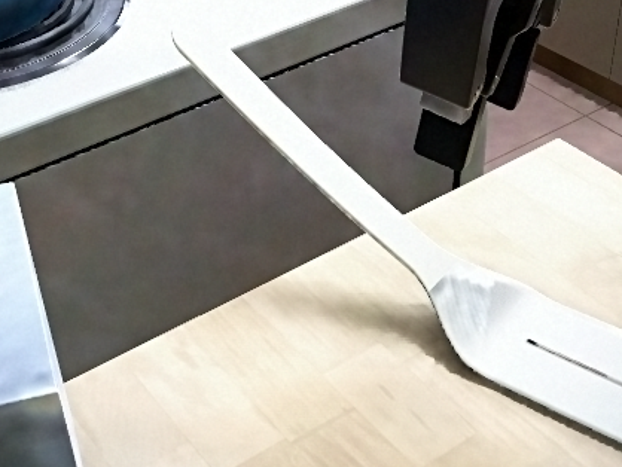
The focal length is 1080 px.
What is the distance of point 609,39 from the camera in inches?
88.08

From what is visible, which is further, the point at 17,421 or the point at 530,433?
the point at 530,433

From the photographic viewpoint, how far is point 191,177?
764 millimetres

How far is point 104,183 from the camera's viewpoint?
2.360ft

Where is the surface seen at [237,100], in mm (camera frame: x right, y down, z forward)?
(-35, -64, 518)

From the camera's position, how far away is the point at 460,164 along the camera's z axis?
414 mm

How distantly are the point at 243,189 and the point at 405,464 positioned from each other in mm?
386

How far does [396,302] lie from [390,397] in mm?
63

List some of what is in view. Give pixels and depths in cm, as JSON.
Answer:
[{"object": "white spatula", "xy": [606, 396], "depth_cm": 47.0}]

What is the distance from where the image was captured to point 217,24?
753 mm

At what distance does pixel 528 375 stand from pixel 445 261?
6.8 cm

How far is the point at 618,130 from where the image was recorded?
2.278 meters

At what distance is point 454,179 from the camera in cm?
95.6

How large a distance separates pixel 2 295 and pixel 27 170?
1.157 ft

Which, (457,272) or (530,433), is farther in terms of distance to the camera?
(457,272)

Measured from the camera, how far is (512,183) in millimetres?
600

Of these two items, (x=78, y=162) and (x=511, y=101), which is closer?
(x=511, y=101)

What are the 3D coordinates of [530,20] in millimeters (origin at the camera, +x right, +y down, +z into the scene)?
(76, -74, 373)
